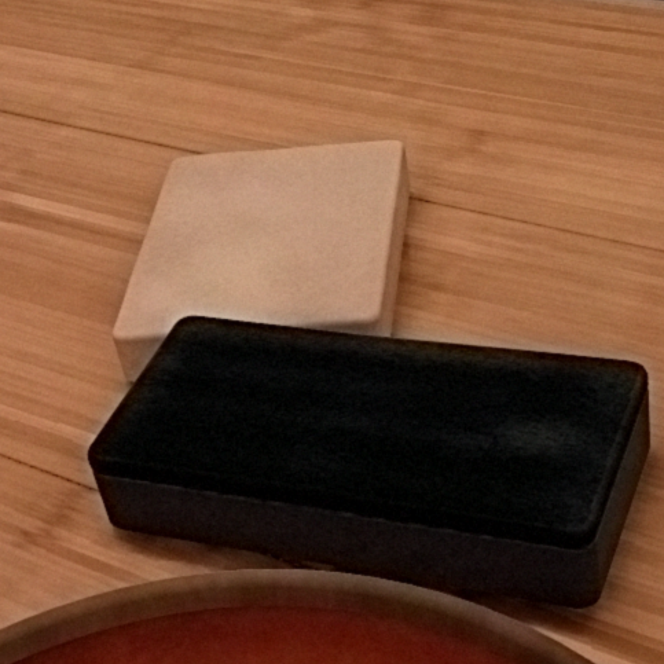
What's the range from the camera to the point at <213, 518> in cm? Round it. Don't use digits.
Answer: thirty-nine centimetres
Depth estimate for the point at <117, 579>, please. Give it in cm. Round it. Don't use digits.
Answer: thirty-nine centimetres
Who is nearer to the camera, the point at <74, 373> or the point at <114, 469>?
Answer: the point at <114, 469>
